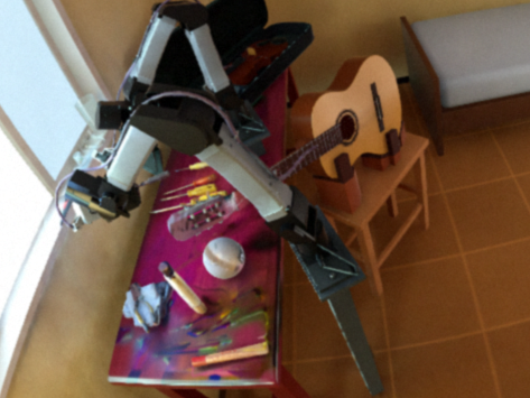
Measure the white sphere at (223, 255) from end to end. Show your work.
Physical size ~ 10.2 cm
Edges: (223, 237), (223, 279)
Size in pixels = 279 - 237 = 42 px
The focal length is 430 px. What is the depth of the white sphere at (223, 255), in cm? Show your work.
Depth = focal length * physical size / size in pixels = 430 * 10.2 / 42 = 104.4 cm
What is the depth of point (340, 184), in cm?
139.0
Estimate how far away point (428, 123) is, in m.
2.454
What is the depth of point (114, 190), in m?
0.753
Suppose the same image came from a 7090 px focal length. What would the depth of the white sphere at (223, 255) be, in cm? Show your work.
Depth = focal length * physical size / size in pixels = 7090 * 10.2 / 42 = 1721.9 cm
